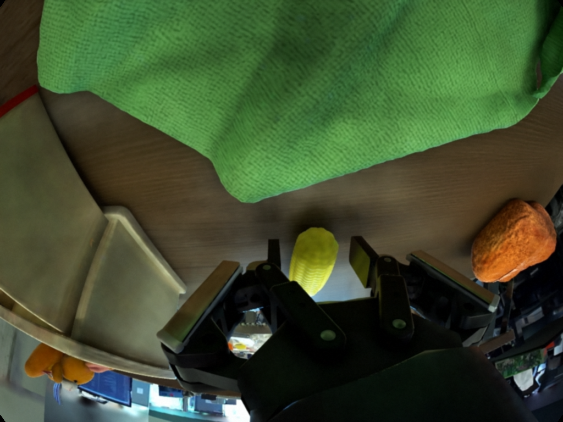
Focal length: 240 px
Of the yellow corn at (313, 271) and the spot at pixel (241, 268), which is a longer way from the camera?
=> The yellow corn at (313, 271)
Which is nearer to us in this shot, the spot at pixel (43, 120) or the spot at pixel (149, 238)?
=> The spot at pixel (43, 120)
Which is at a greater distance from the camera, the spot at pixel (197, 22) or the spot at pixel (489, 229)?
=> The spot at pixel (489, 229)
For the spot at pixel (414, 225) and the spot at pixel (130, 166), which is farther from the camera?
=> The spot at pixel (414, 225)
